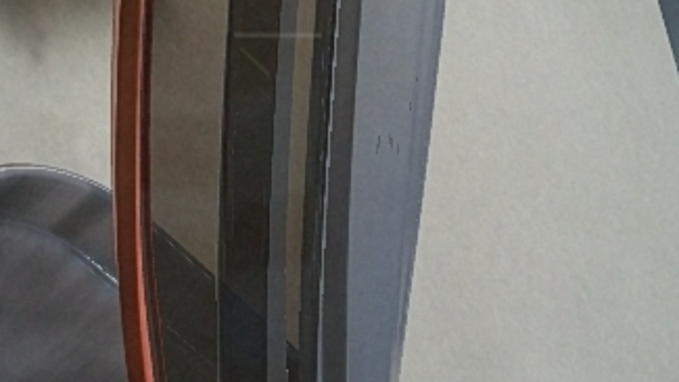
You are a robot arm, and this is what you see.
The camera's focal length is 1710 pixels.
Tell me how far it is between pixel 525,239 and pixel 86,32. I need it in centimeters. Roughly 17.9 cm.
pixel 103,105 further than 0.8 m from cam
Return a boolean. False
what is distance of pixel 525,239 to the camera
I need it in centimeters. Roughly 54.8 cm.
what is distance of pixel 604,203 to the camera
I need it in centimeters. Roughly 60.2 cm.
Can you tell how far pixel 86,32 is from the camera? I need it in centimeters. Roughly 43.2 cm.
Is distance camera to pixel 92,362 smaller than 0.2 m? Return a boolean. False
